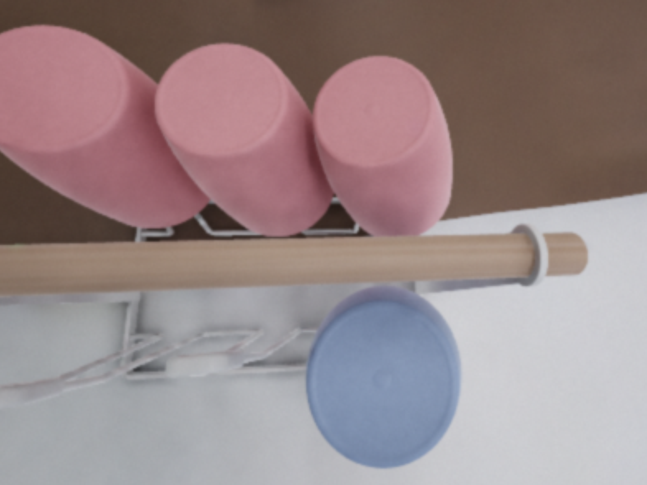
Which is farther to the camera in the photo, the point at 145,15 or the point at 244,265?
the point at 145,15

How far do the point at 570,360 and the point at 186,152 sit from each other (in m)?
0.32

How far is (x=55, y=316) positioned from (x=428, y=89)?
0.32 m

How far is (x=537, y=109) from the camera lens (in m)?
0.28

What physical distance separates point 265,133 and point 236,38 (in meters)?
0.25

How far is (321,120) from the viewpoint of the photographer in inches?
5.41

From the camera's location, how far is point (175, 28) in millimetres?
323

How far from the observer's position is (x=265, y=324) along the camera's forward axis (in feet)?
0.92

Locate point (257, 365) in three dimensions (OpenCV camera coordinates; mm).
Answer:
(-44, 94, 276)

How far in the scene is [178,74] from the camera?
141mm

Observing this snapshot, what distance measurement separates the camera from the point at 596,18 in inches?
11.40

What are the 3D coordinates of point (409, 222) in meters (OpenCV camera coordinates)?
(0.053, -0.012, 0.181)

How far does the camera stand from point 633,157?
0.872 ft

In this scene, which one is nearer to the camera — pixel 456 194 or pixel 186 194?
pixel 186 194

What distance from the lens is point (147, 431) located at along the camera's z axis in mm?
277

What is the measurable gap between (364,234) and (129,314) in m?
0.19

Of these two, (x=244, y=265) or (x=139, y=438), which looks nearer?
(x=244, y=265)
